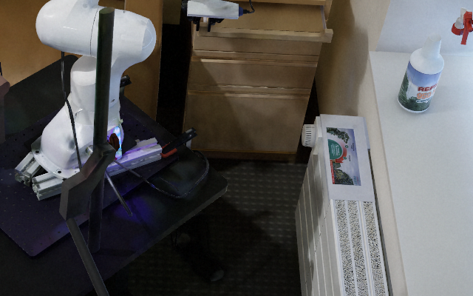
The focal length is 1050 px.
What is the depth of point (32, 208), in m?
2.378
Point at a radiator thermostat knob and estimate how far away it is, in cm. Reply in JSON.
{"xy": [309, 134], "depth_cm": 286.2}
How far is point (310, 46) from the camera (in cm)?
313.3
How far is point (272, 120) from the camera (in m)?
3.370
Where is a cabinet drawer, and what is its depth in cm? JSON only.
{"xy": [263, 129], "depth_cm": 340.0}
